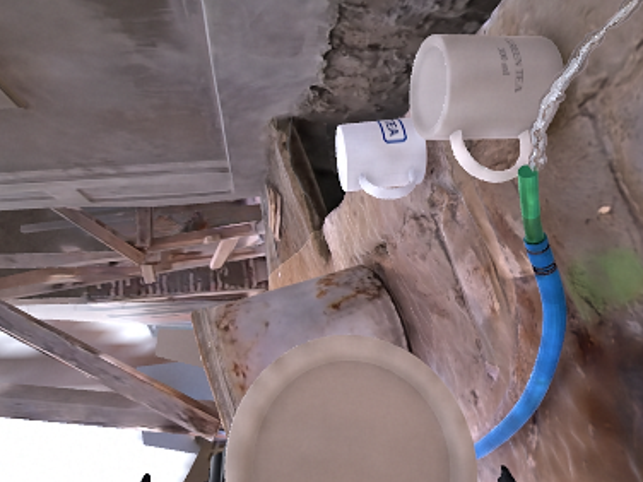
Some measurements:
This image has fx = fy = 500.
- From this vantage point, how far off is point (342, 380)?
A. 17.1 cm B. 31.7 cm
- A
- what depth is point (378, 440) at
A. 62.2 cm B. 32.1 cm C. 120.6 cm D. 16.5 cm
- D
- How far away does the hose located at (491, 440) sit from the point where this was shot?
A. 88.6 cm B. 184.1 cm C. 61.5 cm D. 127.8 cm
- C
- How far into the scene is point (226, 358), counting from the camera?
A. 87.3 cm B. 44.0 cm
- A
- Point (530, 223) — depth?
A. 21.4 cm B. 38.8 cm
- B
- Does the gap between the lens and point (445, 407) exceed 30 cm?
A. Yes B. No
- B
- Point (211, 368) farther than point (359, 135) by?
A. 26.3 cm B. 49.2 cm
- A
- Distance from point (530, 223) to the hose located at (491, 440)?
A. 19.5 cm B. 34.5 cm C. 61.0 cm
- B
